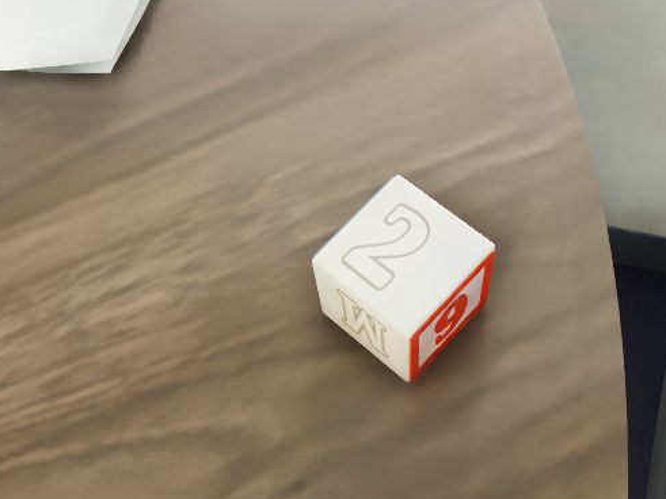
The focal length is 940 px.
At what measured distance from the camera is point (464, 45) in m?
0.269

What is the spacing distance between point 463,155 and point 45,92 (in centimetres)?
12.2

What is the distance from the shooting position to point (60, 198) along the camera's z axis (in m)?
0.257

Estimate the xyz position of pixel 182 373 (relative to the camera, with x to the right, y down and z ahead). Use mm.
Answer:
(-37, 31, 231)

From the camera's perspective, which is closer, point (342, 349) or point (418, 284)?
point (418, 284)

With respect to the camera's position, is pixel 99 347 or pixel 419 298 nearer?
pixel 419 298

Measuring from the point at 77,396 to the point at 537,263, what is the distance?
11.9 cm

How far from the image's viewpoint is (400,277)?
0.674 ft

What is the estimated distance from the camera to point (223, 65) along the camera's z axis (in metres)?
0.272

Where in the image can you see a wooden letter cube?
(414,274)

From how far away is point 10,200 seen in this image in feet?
0.845

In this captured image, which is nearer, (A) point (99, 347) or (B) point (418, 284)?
(B) point (418, 284)

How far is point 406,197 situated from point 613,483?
79 millimetres

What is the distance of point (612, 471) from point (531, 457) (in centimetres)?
1.8

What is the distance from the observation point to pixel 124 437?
22.5cm

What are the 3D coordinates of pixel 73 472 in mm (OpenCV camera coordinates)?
(-62, 54, 222)

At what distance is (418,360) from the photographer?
0.216 metres

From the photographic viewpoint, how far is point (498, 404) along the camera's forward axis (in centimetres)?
22.2
